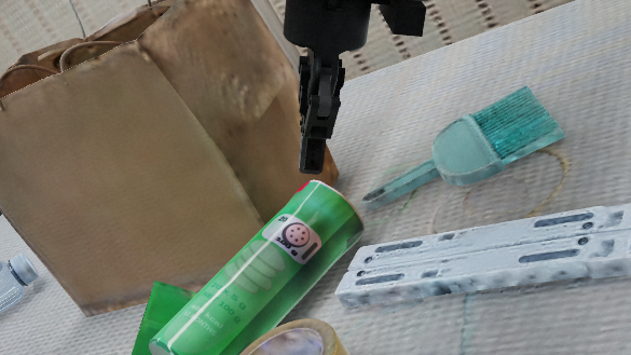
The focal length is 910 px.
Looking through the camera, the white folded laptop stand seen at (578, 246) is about 64.5 centimeters away.
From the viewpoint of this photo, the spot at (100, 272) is 96.1 centimeters away.
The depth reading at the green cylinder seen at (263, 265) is 76.8 centimeters.
